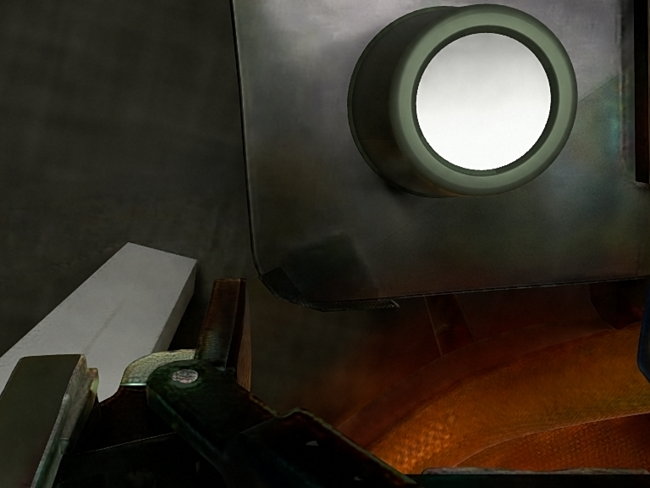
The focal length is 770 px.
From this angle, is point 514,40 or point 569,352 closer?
point 514,40

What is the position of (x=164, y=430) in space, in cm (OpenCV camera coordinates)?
(-2.3, 2.7, 11.1)

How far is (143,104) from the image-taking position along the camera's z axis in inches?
39.95

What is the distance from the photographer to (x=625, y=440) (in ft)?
2.06

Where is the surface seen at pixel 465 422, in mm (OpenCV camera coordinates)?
(71, 90, 390)

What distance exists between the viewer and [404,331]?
1.08 m

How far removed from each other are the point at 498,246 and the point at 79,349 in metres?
0.44

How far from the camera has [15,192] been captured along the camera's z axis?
1.03m

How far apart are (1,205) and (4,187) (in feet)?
0.08

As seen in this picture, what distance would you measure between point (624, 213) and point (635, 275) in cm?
2.4

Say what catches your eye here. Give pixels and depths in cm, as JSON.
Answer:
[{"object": "dark green cup", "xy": [506, 68], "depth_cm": 21.5}]

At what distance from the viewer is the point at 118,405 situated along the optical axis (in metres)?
0.12

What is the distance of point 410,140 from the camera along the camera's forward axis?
8.48 inches

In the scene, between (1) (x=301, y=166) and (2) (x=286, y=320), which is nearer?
(1) (x=301, y=166)

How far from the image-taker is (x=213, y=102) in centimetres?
101.9

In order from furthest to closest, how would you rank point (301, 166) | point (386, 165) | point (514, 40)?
point (301, 166) → point (386, 165) → point (514, 40)

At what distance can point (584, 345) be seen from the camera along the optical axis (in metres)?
0.34

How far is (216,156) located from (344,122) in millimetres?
773
